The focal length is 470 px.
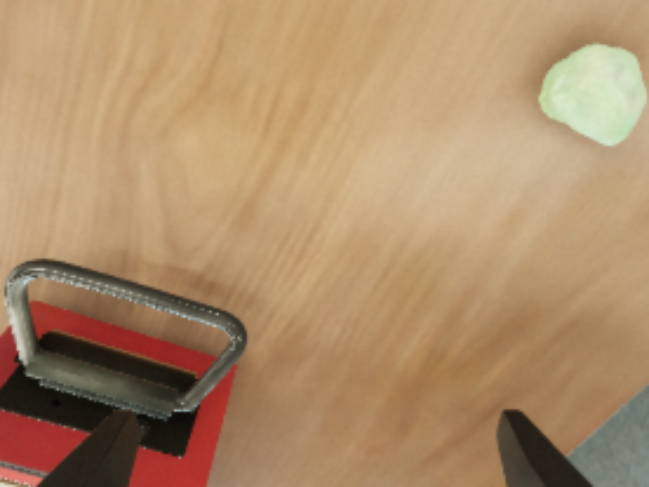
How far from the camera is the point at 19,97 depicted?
19.9cm

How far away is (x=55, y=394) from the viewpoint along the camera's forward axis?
22.0 cm

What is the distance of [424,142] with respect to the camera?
20.5 centimetres

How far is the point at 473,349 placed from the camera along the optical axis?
27.0 centimetres

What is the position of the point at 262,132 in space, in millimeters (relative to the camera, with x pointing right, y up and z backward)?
(-27, 49, -205)

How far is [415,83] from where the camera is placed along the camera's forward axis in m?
0.192

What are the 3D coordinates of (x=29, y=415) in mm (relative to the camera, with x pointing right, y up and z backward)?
(-125, -72, -209)

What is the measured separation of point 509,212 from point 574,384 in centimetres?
13.0

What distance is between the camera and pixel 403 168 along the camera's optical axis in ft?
0.695

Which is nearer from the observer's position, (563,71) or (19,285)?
(563,71)

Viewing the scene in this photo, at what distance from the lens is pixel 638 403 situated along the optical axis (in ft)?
0.958

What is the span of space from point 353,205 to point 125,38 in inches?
4.67

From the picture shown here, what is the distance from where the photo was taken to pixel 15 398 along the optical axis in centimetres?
21.2

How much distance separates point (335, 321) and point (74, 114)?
161 mm

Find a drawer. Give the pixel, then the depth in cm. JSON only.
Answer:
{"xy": [50, 389], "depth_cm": 22.1}

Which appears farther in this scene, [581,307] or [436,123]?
[581,307]

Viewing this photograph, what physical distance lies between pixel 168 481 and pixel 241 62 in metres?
0.180

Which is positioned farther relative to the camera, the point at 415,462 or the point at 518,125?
the point at 415,462
